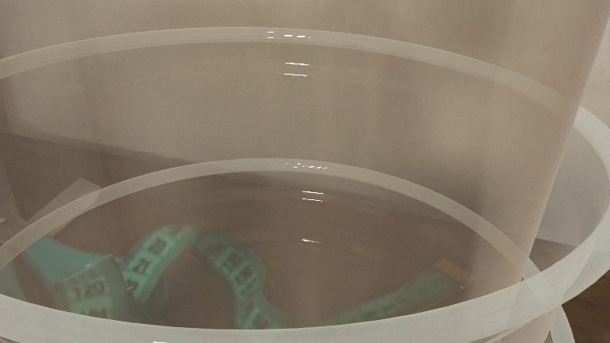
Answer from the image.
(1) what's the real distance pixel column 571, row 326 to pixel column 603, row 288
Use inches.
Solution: Looks like 1.3 inches.
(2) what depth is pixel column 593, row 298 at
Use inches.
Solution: 10.0 inches, roughly.
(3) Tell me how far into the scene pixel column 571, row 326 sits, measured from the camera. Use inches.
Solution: 9.4 inches from the camera.
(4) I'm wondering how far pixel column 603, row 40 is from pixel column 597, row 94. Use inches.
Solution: ~1.0 inches
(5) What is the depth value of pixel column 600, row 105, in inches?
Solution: That's 10.9 inches.
